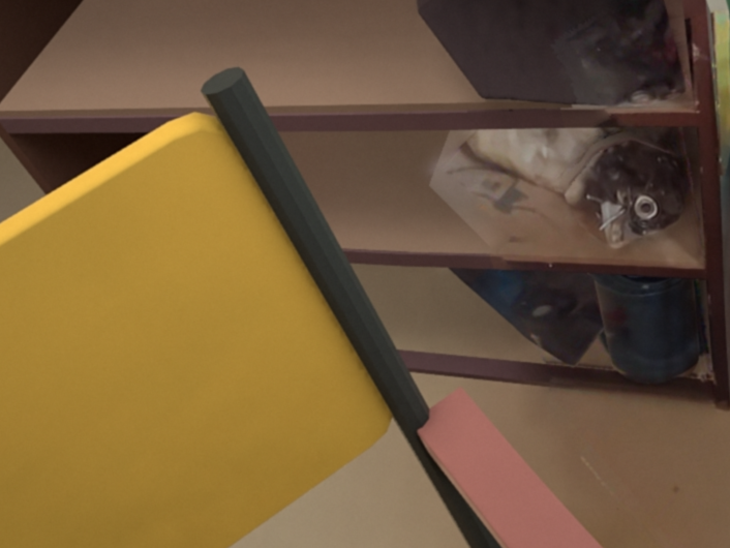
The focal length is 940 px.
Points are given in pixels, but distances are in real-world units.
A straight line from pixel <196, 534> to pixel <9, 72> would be 89.4 centimeters long.
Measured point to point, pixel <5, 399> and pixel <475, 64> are 57.3 centimeters apart.
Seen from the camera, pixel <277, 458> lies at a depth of 58.6 centimeters.
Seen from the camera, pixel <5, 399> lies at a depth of 49.4 centimeters.
